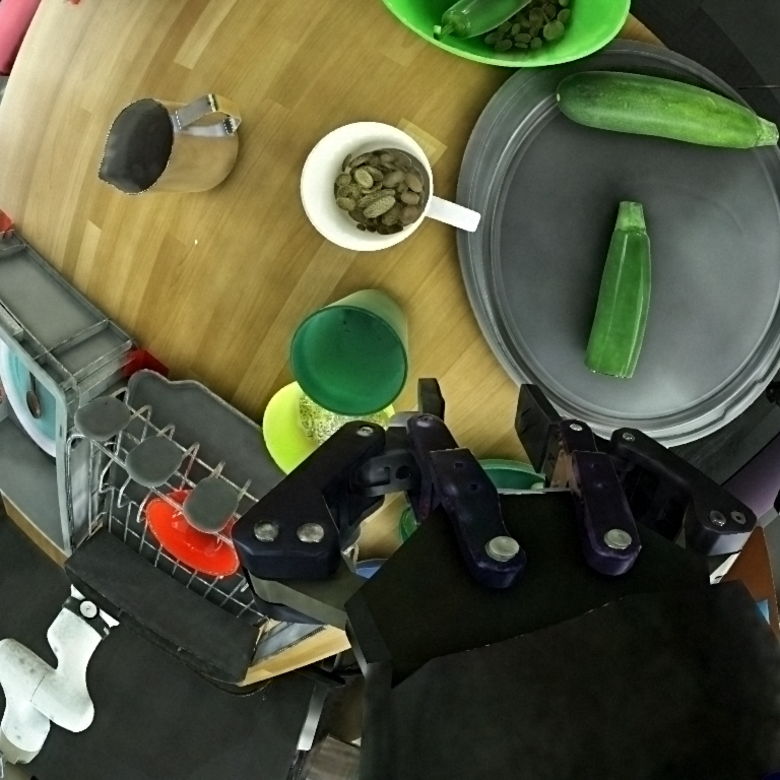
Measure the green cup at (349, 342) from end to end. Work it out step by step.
Real size: about 7.9 cm
Endpoints: (349, 295), (349, 416)
Size in pixels = 416 - 295 = 121 px
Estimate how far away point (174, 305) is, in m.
0.335
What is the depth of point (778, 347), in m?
0.239
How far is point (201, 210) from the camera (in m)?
0.288
